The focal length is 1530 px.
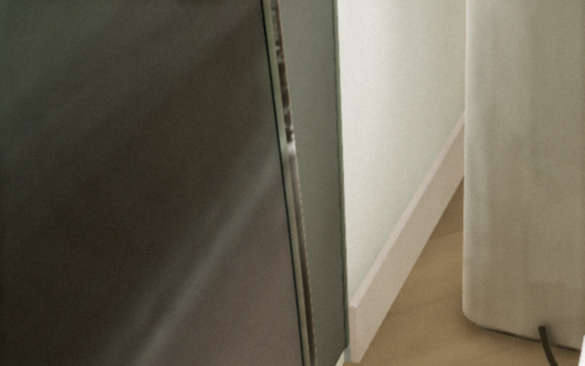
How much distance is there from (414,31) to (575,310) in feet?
0.953

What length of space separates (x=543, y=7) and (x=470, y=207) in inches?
8.37

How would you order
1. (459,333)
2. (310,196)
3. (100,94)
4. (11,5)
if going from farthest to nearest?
(459,333), (310,196), (100,94), (11,5)

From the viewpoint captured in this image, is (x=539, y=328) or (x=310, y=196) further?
(x=539, y=328)

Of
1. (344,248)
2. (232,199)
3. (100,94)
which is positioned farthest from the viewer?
(344,248)

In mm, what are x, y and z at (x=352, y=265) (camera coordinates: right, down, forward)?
(52, 72, 1336)

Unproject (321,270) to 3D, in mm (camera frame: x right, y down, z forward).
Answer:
(24, 72, 1256)

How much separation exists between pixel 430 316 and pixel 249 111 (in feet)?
3.591

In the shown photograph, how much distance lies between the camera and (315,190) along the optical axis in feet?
3.969

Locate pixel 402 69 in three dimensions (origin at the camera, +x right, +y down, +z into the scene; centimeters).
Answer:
(9.9, -10.3, 138.1)

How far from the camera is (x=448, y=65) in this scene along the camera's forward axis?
1.529 metres

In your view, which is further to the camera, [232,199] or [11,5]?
[232,199]

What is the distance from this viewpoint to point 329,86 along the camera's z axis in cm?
120.3

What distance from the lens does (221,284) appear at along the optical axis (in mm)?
352

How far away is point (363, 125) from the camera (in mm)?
1300

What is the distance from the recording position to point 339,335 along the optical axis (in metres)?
1.336

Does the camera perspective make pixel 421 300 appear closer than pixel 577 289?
No

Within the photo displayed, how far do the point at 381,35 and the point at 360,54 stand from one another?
53 millimetres

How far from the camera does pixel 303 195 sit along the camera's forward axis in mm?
1181

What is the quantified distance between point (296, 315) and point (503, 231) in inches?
36.84

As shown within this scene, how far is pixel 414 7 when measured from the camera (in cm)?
138.5

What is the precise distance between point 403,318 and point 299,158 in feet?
1.049

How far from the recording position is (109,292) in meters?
0.296
